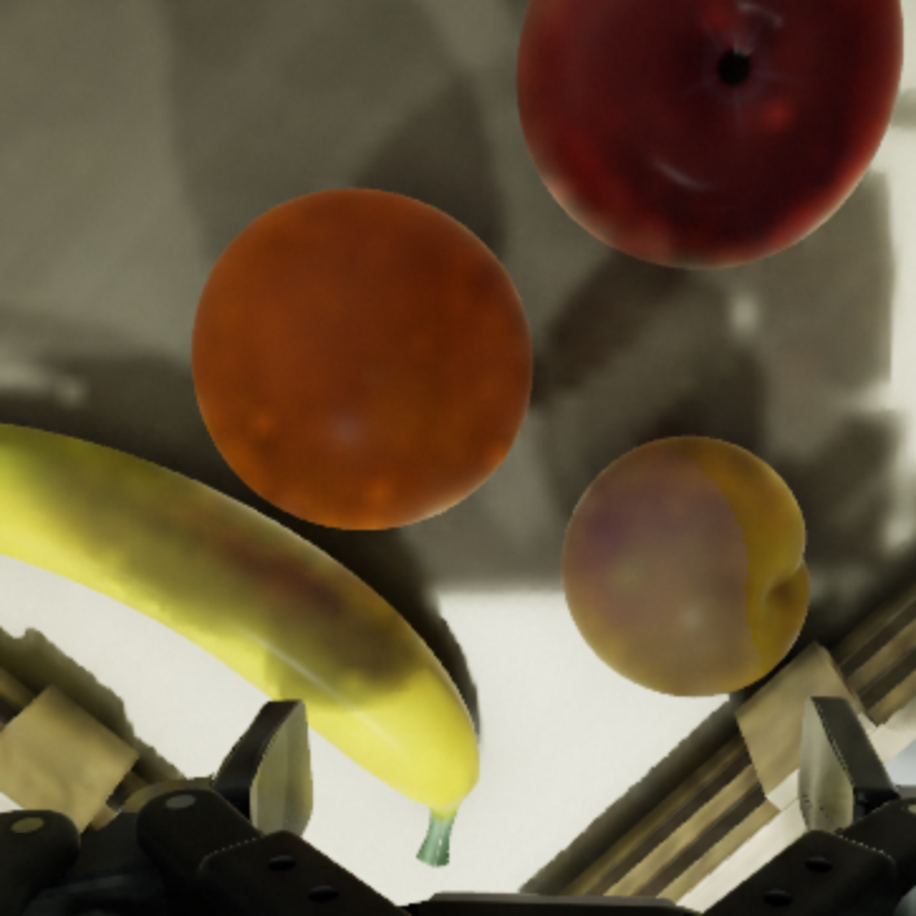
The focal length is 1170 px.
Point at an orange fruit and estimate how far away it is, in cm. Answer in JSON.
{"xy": [427, 377], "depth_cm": 22.5}
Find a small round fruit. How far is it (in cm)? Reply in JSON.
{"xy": [707, 518], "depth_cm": 25.2}
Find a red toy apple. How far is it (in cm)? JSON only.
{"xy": [639, 54], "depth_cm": 20.2}
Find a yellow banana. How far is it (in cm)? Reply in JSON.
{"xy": [61, 508], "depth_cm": 26.1}
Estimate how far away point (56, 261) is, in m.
0.279
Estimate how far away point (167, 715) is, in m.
0.316
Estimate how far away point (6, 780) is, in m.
0.272
